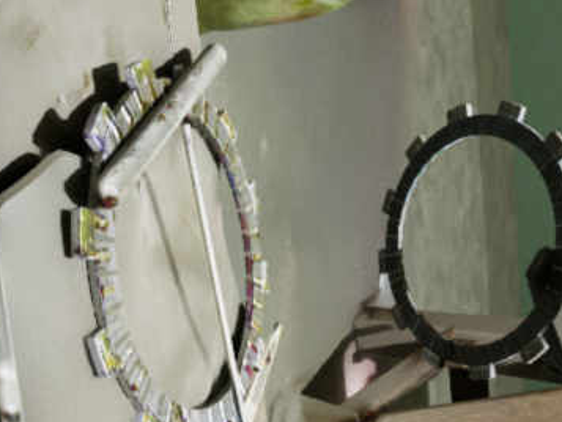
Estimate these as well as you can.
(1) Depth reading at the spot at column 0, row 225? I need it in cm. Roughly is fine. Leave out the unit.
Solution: 18
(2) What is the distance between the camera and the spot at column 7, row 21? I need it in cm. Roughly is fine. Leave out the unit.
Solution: 20
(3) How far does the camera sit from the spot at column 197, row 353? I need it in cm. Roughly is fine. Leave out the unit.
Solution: 25
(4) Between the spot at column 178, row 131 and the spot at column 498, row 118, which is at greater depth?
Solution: spot at column 498, row 118
